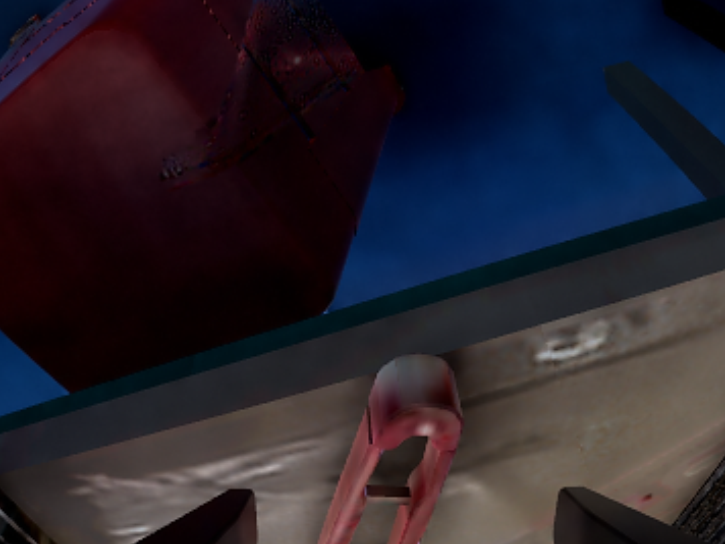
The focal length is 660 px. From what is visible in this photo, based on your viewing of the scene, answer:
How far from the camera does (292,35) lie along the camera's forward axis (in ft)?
1.939

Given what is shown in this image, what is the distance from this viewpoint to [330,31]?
0.701 meters

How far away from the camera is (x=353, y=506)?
131mm

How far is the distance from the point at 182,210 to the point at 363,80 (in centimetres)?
36.8

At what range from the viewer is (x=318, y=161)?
0.538 meters

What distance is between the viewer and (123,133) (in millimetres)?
402

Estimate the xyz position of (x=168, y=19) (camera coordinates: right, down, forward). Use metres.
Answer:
(-0.126, -0.168, 0.402)

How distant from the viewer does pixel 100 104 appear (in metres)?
0.389

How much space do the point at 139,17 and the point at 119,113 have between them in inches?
2.45

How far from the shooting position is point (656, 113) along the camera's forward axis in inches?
28.14

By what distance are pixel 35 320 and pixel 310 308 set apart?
223 mm

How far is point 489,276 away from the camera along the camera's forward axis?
0.460ft

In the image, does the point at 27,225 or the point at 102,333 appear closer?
the point at 27,225

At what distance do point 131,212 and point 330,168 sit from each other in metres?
0.184

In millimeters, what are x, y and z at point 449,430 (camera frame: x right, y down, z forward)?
(15, 28, 115)
